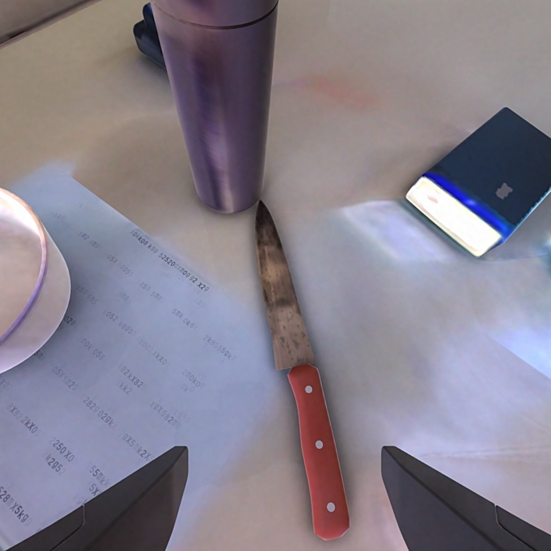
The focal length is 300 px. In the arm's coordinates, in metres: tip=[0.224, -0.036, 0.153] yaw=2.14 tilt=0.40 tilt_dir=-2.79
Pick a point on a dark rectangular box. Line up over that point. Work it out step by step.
Dark rectangular box: pixel (510, 149)
Where the gripper would land: (263, 425)
Gap right in the image ≈ 0.234 m
Gap up in the image ≈ 0.242 m
Image right, in the arm's axes = (cos(yaw), sin(yaw)) = (cos(2.14), sin(2.14)) = (-0.539, 0.842)
Image up, in the arm's axes = (-sin(yaw), cos(yaw)) = (-0.842, -0.539)
Move = gap right × image right + gap up × image up = 0.234 × (-0.539, 0.842) + 0.242 × (-0.842, -0.539) = (-0.330, 0.067) m
Goal = tip + move = (0.224, -0.036) + (-0.330, 0.067) = (-0.106, 0.031) m
Length of the move = √((-0.330)² + 0.067²) = 0.337 m
Lined up before moving (within 0.02 m)? 0.337 ≥ 0.02, so no
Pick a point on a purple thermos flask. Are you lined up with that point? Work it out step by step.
Purple thermos flask: pixel (209, 92)
Where the gripper would land: (263, 425)
Gap right in the image ≈ -0.039 m
Gap up in the image ≈ 0.175 m
Image right, in the arm's axes = (cos(yaw), sin(yaw)) = (cos(2.14), sin(2.14)) = (-0.539, 0.842)
Image up, in the arm's axes = (-sin(yaw), cos(yaw)) = (-0.842, -0.539)
Move = gap right × image right + gap up × image up = -0.039 × (-0.539, 0.842) + 0.175 × (-0.842, -0.539) = (-0.126, -0.127) m
Goal = tip + move = (0.224, -0.036) + (-0.126, -0.127) = (0.098, -0.163) m
Length of the move = √((-0.126)² + (-0.127)²) = 0.179 m
Lined up (within 0.02 m)? 0.179 ≥ 0.02, so no
